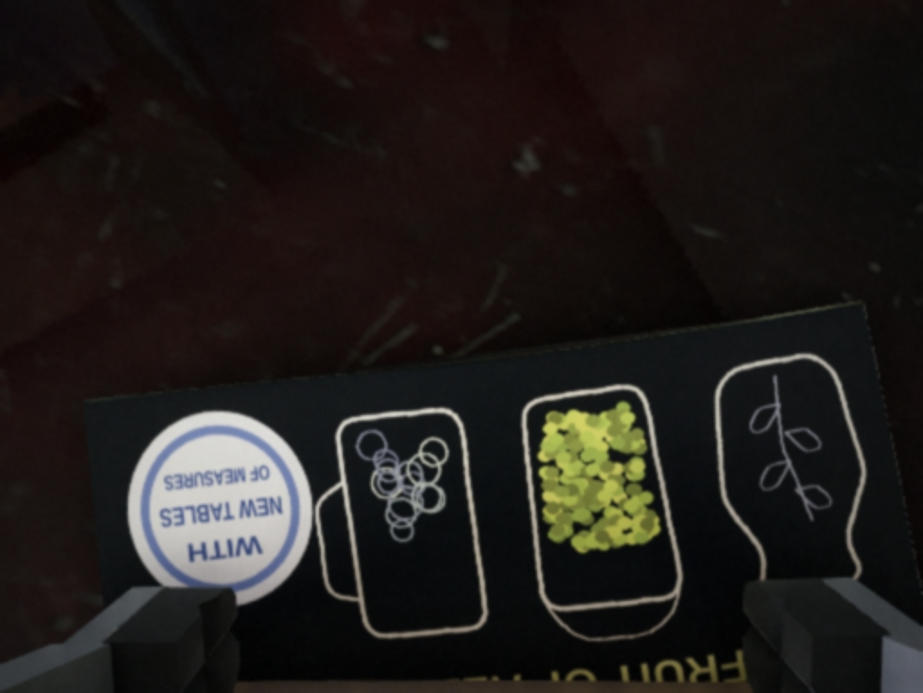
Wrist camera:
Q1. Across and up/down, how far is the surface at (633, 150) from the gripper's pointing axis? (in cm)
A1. right: 3.6 centimetres, up: 8.7 centimetres

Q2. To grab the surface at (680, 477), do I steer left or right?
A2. right

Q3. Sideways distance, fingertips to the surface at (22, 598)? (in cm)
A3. left: 10.7 centimetres

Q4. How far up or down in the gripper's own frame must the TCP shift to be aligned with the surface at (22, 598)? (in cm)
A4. down: 1.8 centimetres

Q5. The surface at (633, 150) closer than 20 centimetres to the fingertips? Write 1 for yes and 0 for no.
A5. 1

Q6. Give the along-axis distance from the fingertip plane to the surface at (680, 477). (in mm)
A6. roughly 15 millimetres

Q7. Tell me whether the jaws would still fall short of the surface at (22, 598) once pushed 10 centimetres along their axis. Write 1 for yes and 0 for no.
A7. 0

